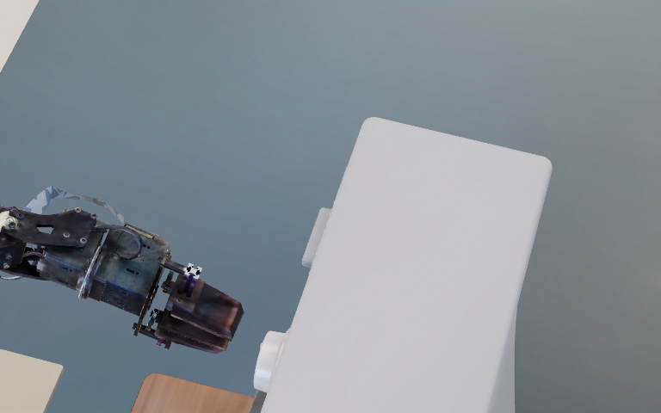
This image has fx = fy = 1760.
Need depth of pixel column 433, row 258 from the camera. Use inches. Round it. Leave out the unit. 45
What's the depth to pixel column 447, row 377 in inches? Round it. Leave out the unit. 43
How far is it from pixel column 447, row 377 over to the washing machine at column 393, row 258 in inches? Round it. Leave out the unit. 4
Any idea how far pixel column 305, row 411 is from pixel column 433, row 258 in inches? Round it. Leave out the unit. 6
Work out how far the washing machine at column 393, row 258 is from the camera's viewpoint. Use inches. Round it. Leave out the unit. 45
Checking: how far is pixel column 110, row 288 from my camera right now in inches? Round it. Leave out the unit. 48
